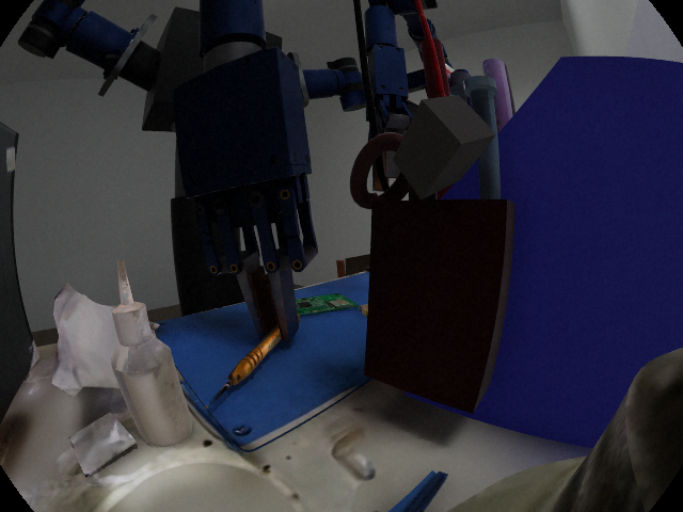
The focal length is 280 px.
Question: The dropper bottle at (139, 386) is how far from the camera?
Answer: 81 millimetres.

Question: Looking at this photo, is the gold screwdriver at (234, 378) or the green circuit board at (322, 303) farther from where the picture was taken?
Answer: The green circuit board.

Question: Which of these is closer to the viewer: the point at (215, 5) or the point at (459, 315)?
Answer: The point at (459, 315).

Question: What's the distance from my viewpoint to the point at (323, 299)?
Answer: 315 millimetres.

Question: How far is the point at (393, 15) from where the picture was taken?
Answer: 301 millimetres.

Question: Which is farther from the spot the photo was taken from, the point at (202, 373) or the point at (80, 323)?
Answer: The point at (202, 373).

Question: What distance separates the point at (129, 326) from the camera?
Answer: 84 millimetres.

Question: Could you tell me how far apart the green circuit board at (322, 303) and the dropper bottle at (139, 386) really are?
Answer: 226 millimetres.

